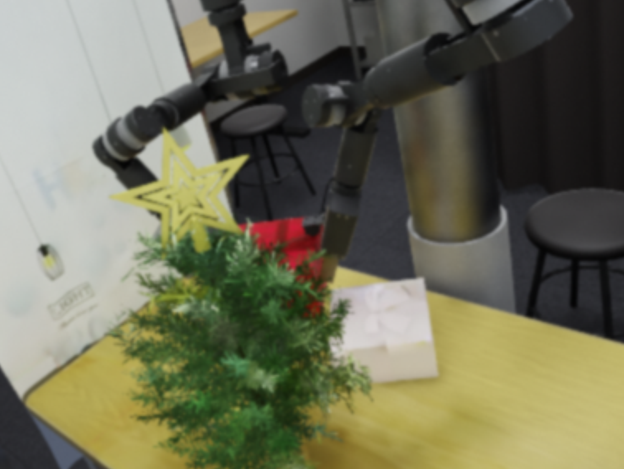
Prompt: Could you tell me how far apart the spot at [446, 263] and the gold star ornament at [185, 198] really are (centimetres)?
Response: 63.5cm

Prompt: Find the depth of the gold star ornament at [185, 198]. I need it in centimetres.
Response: 69.9cm

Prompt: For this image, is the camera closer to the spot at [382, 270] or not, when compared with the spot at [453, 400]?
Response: no

